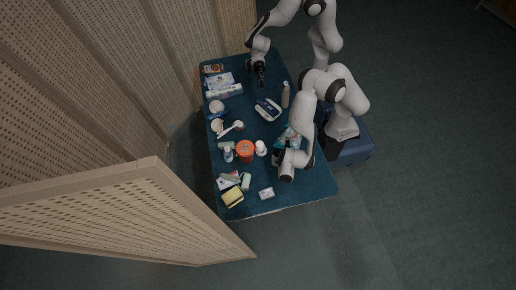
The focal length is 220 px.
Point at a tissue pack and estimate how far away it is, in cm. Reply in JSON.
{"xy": [230, 80], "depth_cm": 166.8}
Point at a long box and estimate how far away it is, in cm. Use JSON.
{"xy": [227, 93], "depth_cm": 167.2}
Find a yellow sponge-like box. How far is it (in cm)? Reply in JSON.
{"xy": [236, 193], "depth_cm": 125.7}
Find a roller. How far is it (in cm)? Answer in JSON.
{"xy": [246, 181], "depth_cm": 131.4}
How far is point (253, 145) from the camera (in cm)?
134.6
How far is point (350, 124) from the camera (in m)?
1.396
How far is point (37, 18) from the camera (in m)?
1.051
